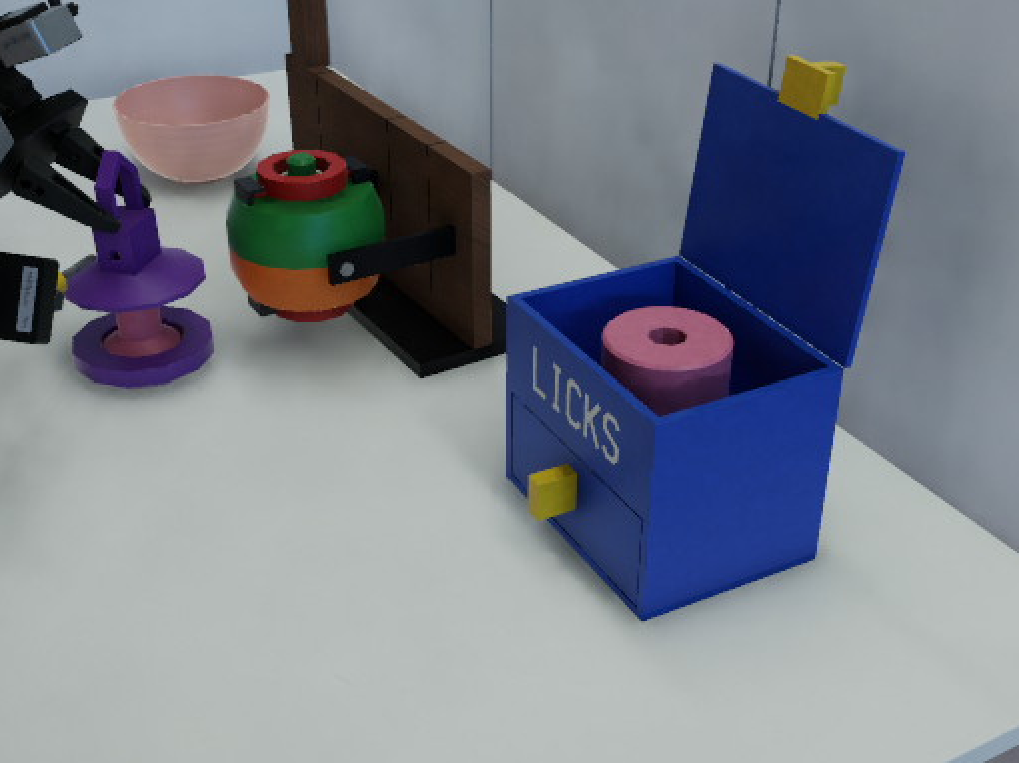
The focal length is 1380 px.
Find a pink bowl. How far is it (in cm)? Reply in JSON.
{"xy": [169, 121], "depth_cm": 136.4}
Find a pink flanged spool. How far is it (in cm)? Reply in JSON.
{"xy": [149, 337], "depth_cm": 100.6}
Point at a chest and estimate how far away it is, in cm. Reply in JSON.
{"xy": [765, 473], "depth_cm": 76.9}
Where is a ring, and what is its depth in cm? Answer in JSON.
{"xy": [271, 183], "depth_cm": 95.4}
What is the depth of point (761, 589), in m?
0.805
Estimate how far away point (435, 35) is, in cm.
137.7
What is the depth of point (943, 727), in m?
0.711
